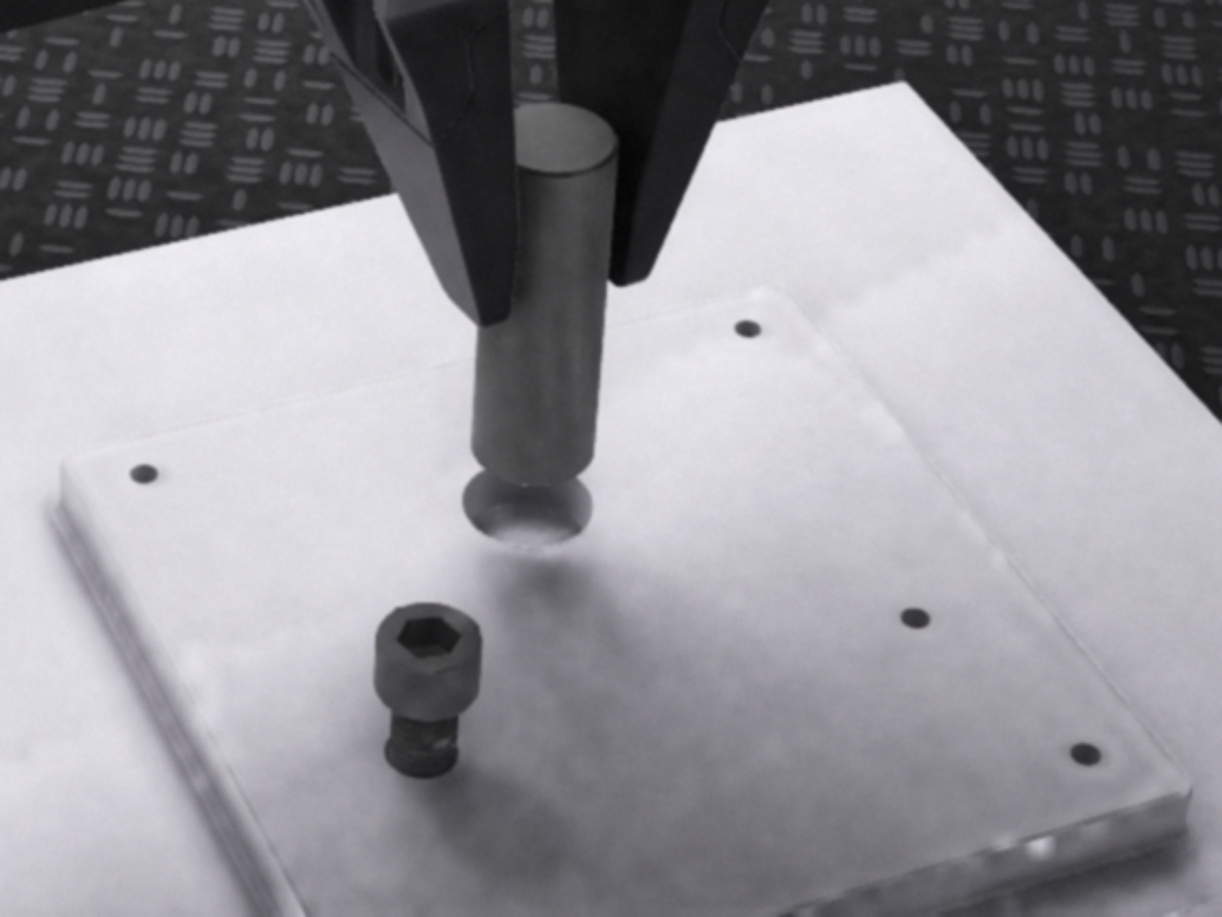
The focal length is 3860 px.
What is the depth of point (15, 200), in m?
0.59
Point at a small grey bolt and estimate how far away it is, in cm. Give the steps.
Position in the image: (410, 650)
Endpoints: (427, 602), (427, 779)
Apparent size = 779 − 602 = 177 px
True size ≈ 2.2 cm
Depth = focal length × true size / apparent size = 3860 × 2.2 / 177 = 48.0 cm
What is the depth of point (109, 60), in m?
0.62
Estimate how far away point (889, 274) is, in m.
0.57
